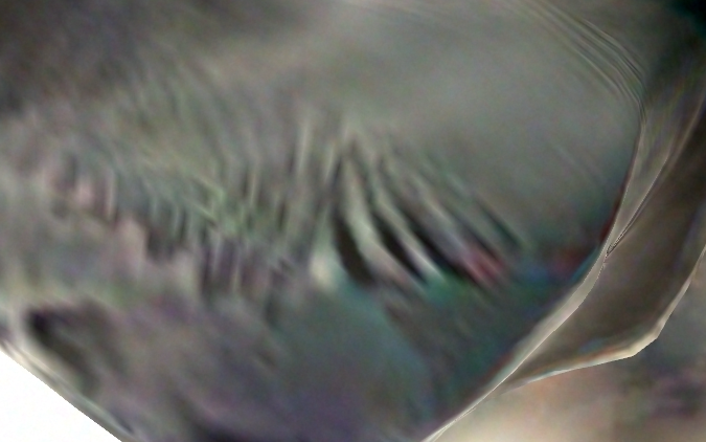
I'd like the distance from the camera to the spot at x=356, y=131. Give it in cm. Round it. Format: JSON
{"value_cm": 55}
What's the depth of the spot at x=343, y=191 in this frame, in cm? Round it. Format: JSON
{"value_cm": 56}
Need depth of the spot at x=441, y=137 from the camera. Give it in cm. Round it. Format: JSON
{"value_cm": 54}
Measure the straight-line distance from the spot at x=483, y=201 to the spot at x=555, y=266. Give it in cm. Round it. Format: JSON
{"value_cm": 2}
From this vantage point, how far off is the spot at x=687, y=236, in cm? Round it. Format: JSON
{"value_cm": 62}
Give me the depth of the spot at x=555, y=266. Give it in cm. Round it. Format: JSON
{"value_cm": 53}
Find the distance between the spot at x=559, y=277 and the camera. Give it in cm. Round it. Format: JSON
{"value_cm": 53}
